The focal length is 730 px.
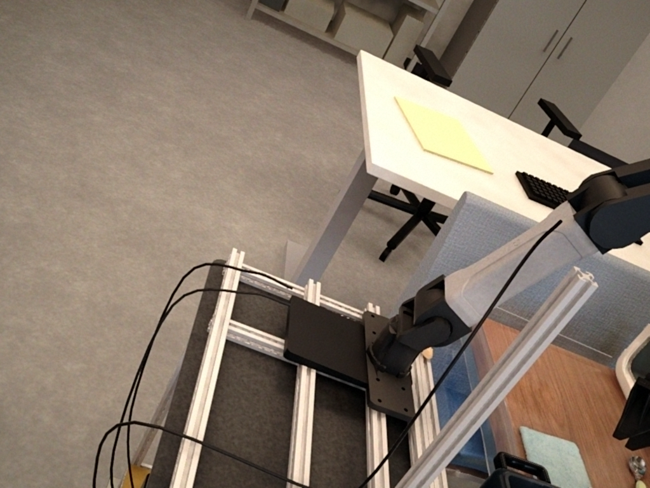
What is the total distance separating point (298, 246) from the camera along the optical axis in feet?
8.146

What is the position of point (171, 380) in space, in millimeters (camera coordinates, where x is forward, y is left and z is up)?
(1246, 263, -235)

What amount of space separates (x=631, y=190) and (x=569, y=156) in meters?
1.496

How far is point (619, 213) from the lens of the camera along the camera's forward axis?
846mm

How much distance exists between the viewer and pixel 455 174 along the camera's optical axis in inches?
67.45

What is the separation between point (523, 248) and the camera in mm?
915

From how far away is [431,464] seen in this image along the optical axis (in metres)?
0.761

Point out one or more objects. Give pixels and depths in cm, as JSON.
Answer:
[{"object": "black keyboard", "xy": [536, 185], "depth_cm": 184.7}, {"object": "spoon", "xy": [641, 468], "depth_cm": 113.8}]

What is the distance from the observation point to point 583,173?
2.194 m

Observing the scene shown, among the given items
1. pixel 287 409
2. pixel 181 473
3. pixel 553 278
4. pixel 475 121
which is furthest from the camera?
pixel 475 121

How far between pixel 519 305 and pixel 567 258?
0.497 meters

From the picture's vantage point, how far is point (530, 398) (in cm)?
116.5

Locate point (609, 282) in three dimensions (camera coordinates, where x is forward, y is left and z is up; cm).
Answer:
(139.2, -54.7, -7.4)

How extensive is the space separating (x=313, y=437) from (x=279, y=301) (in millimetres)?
183

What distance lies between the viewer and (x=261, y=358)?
1.011 metres

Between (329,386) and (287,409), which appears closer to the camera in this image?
(287,409)

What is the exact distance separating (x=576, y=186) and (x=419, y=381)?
1.208 metres

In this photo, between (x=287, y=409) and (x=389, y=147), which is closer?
(x=287, y=409)
